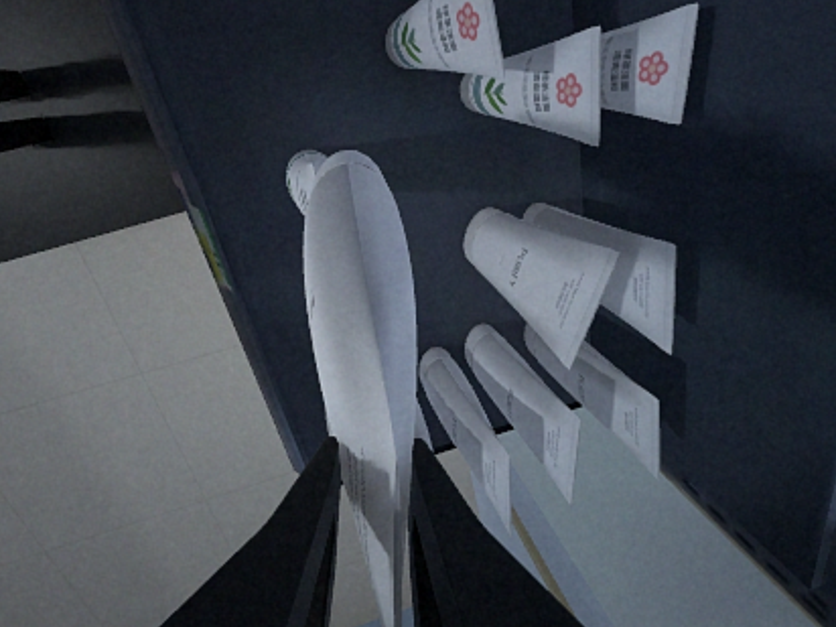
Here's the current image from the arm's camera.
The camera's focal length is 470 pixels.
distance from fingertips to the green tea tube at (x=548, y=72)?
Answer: 248 mm
